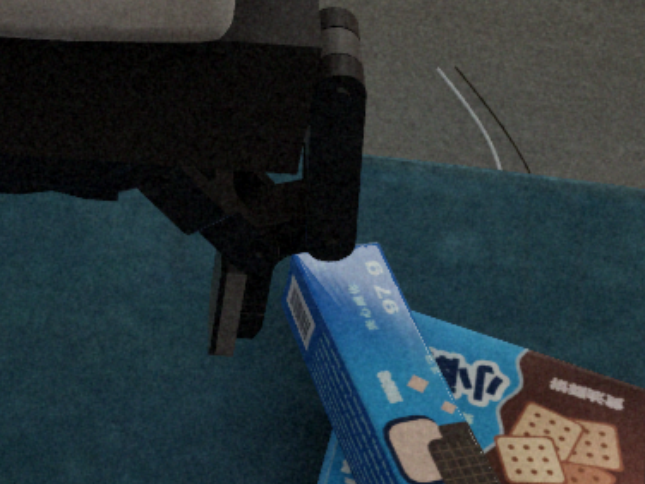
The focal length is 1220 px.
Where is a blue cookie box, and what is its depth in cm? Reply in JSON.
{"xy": [390, 364], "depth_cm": 62.4}
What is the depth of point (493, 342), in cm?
70.0
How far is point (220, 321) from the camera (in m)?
0.322
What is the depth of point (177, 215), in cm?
28.4
